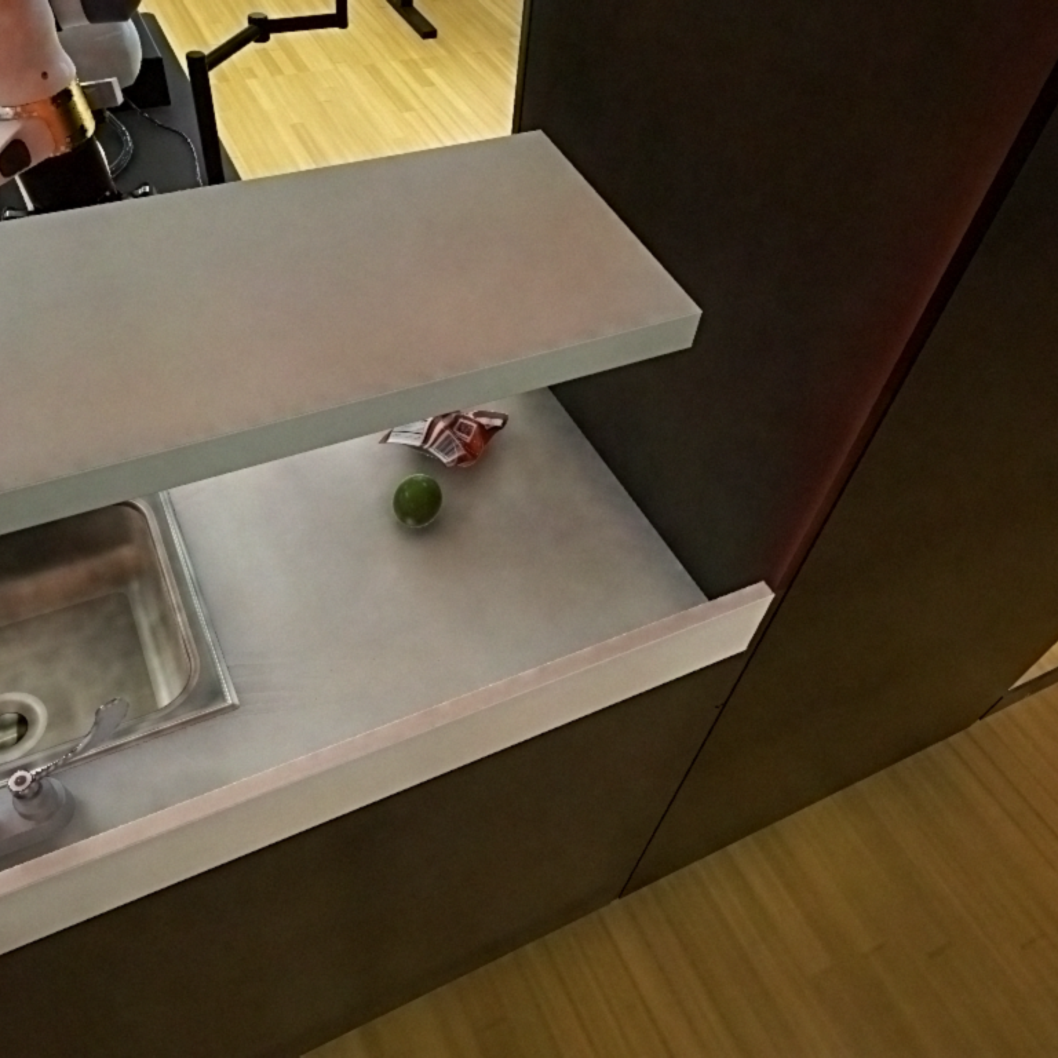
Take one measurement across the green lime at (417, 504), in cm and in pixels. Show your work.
Real size ≈ 6.3 cm
Edges: (417, 473), (417, 527)
Size in the image = 527 - 473 = 54 px
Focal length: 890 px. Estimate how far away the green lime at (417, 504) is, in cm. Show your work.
Depth = focal length * real size / size in the image = 890 * 6.3 / 54 = 103.8 cm
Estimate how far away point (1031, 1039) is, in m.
1.52
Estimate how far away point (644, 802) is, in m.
1.23
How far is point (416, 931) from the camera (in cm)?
121.0
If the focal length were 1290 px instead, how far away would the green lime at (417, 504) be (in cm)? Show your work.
Depth = focal length * real size / size in the image = 1290 * 6.3 / 54 = 150.5 cm
